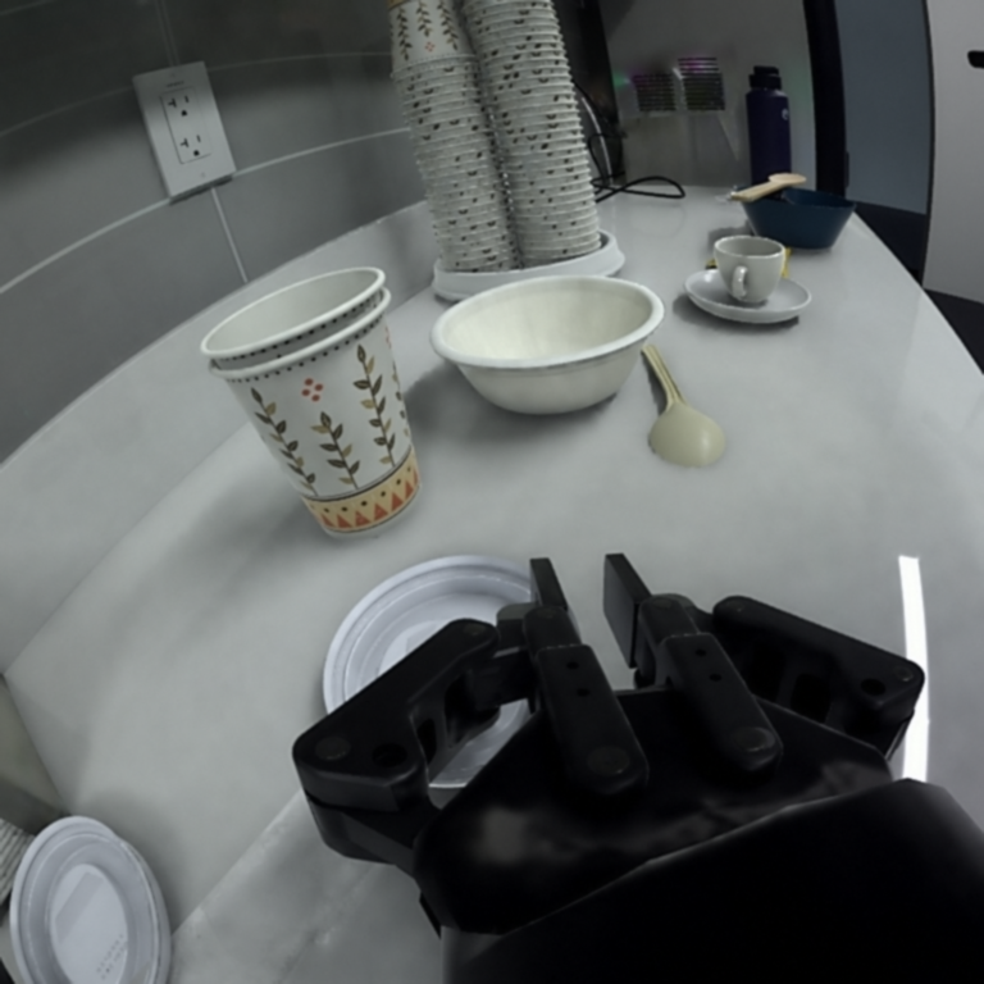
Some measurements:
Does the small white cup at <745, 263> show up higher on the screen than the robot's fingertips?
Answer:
yes
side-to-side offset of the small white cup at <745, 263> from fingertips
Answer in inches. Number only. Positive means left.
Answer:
-7.4
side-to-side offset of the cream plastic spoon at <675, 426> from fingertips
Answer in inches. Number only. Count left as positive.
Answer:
-3.1
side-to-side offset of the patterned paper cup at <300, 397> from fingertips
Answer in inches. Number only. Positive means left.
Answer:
4.1
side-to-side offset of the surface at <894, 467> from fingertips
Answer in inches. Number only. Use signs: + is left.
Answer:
-7.9
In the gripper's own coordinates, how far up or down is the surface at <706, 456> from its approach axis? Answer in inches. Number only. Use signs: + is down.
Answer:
-1.0
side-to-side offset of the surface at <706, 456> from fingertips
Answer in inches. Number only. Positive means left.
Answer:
-3.6
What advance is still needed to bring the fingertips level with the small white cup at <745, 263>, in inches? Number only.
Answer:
8.8
